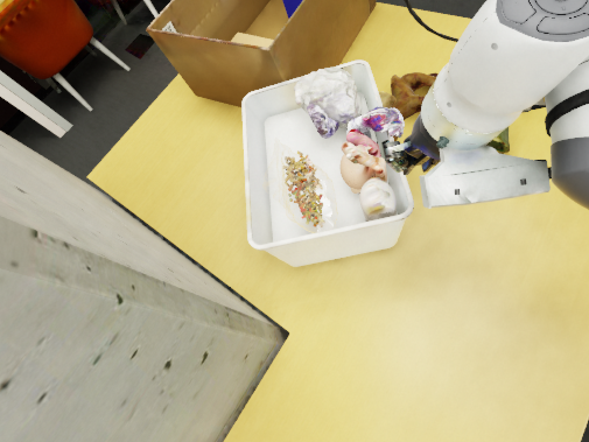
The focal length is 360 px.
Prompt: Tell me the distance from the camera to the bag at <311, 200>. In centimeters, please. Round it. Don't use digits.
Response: sixty-three centimetres

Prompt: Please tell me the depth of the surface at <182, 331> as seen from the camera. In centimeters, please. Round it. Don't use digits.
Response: forty-five centimetres

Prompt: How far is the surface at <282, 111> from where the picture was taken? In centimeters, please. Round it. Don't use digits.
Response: eighty-five centimetres

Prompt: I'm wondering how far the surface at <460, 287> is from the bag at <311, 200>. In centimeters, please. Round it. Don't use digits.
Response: thirty-two centimetres

